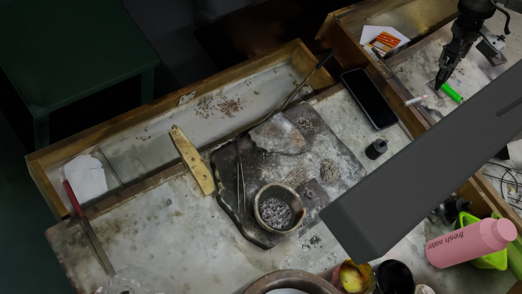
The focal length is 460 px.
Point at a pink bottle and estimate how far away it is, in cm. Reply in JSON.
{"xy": [443, 253], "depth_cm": 94.5}
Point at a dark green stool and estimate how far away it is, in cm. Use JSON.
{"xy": [32, 43], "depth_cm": 127.7}
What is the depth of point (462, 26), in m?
0.94
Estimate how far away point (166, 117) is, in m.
1.08
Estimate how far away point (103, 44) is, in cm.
134.0
